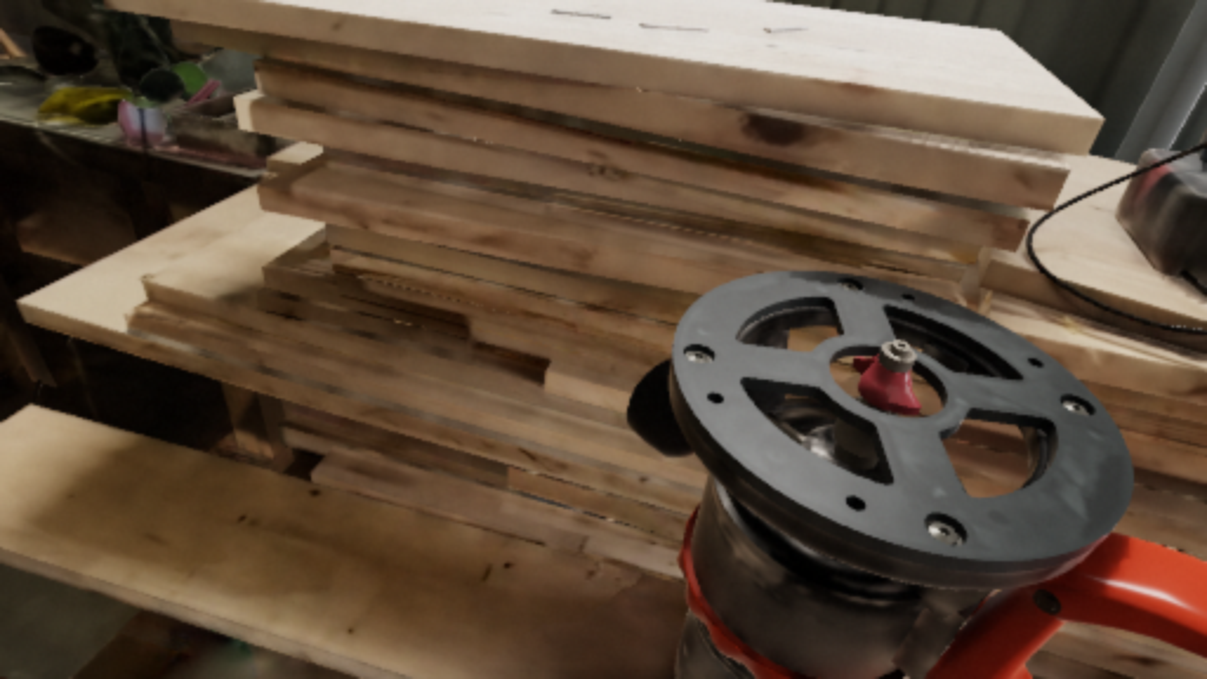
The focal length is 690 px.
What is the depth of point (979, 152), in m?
0.313
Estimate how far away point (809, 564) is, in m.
0.258
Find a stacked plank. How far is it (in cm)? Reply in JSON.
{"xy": [800, 144], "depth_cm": 33.6}
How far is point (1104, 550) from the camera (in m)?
0.223
